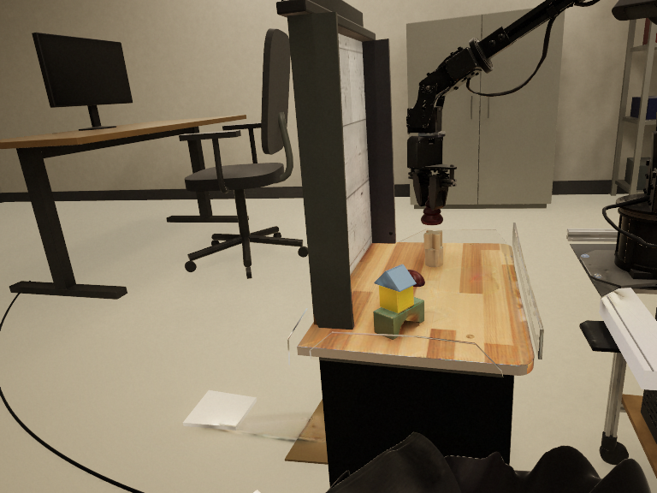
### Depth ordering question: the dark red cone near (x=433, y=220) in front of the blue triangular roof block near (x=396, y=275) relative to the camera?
No

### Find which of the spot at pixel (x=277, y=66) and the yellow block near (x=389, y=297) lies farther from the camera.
The spot at pixel (x=277, y=66) lies farther out.

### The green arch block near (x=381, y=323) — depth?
The camera is 539 millimeters from the green arch block near (x=381, y=323).

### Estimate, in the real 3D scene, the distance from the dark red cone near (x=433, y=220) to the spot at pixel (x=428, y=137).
About 125 millimeters, straight-line.

